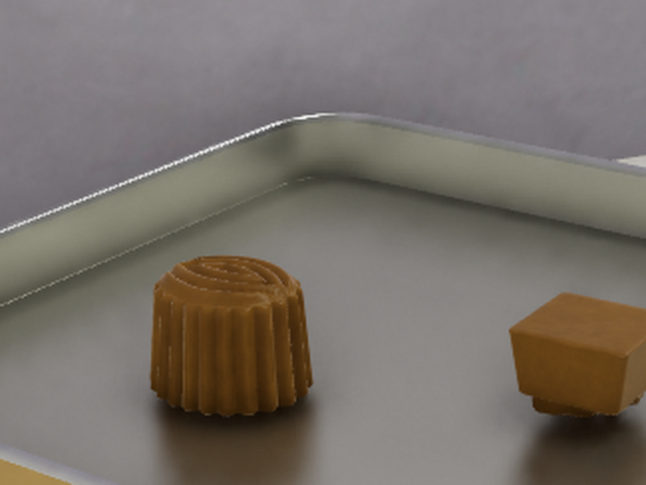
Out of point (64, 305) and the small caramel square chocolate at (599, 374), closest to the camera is the small caramel square chocolate at (599, 374).
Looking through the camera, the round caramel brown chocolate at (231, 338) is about 35 centimetres away.
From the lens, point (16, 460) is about 31 centimetres away.
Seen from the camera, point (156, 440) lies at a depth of 34 centimetres.
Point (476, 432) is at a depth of 35 centimetres.
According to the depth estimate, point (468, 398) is 36 centimetres from the camera.
